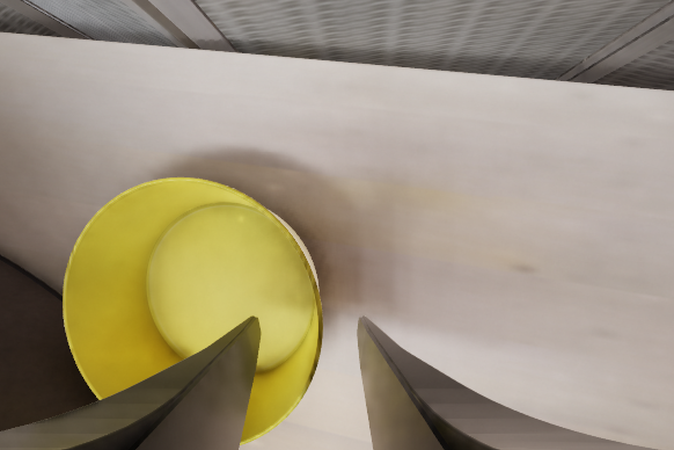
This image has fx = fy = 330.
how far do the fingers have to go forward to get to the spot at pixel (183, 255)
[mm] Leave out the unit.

54

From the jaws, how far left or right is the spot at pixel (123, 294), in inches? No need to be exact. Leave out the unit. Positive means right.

-4

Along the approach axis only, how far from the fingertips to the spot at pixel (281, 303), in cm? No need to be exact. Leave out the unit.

3

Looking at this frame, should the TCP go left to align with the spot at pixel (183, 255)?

yes

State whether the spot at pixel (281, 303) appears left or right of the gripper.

left

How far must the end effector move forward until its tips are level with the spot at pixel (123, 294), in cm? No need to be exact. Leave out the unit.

3

